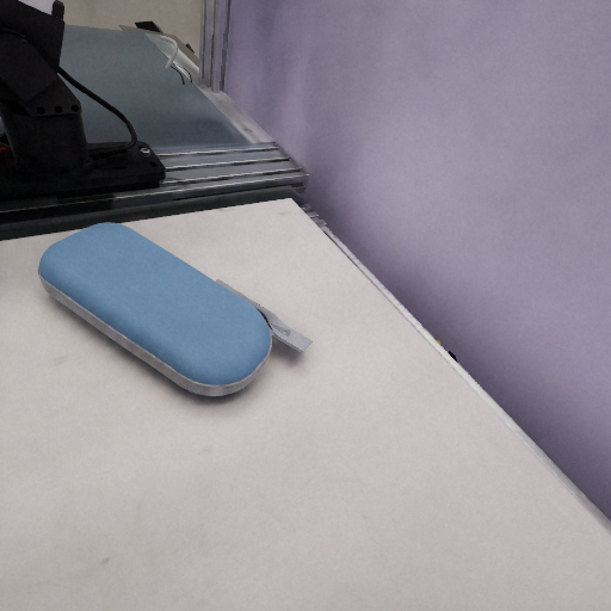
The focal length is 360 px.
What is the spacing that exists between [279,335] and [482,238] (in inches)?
8.55

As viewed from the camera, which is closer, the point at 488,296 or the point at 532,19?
the point at 532,19

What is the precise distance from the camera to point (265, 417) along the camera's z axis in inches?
10.26

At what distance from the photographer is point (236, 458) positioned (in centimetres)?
23.7

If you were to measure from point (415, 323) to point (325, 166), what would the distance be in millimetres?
248

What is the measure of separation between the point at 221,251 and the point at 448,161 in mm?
239

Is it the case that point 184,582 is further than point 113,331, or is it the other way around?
point 113,331

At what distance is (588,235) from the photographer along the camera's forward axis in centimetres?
27.6

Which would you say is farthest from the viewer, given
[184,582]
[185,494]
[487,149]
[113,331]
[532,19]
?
[487,149]

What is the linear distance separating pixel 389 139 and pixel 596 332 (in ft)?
0.883

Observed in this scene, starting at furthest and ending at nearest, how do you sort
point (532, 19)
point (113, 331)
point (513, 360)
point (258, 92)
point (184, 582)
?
point (258, 92) > point (513, 360) > point (532, 19) > point (113, 331) > point (184, 582)

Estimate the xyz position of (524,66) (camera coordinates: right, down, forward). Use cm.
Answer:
(16.9, -18.5, 27.8)

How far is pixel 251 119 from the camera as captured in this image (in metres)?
0.582

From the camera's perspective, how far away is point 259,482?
0.231 metres

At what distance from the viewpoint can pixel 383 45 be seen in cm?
36.8

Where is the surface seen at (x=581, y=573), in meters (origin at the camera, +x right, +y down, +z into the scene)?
(0.188, 0.182, 0.244)

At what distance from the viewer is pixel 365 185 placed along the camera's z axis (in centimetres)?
43.9

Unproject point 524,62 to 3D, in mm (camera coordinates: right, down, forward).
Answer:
(169, -188, 278)

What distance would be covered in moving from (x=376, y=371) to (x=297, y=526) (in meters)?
0.139

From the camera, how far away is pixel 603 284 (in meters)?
0.277

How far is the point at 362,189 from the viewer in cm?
44.5

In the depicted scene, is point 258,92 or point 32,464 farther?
point 258,92

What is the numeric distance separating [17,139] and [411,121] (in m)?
0.366
